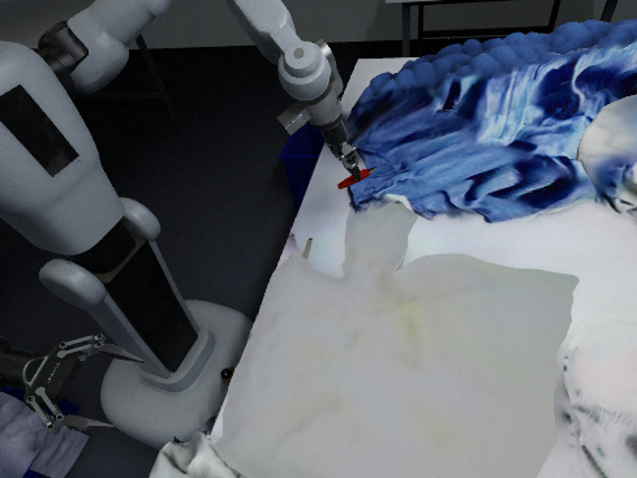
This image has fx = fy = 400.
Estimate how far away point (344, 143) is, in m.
0.855
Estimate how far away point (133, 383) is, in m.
1.454
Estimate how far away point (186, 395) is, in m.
1.399
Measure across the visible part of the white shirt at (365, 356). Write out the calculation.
Real span ≈ 57.0 cm
Opposite edges: (259, 315), (554, 430)
Span in the image = √((554 - 259)² + (430 - 315)²) = 317 px
